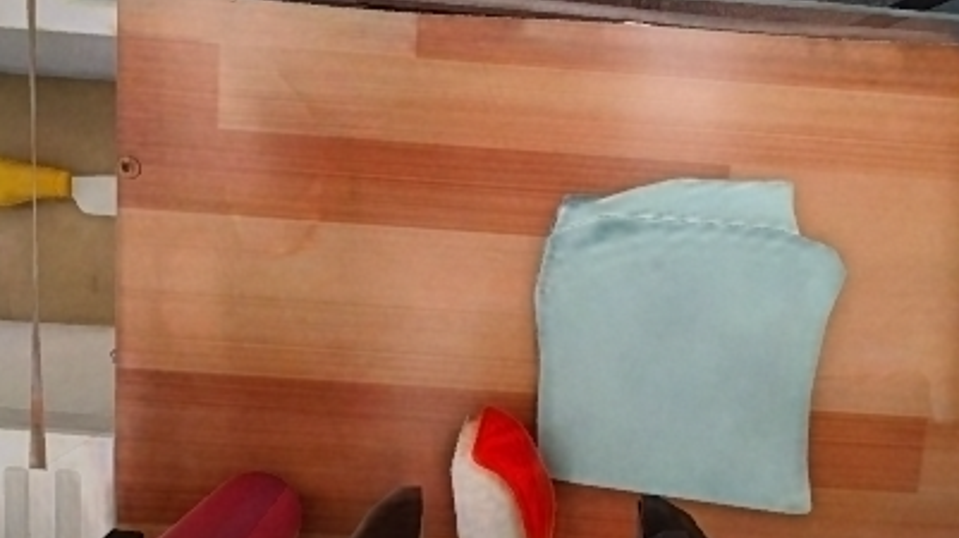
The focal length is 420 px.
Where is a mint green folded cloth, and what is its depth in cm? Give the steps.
Pixel: (713, 266)
Opposite edges: (536, 311), (819, 351)
Apparent span = √((819 − 536)² + (351 − 311)²) = 286 px
True span ≈ 10.3 cm
Depth = focal length × true span ÷ apparent span = 420 × 10.3 ÷ 286 = 15.1 cm
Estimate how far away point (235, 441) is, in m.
0.155
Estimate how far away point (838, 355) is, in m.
0.156
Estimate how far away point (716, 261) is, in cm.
14.7
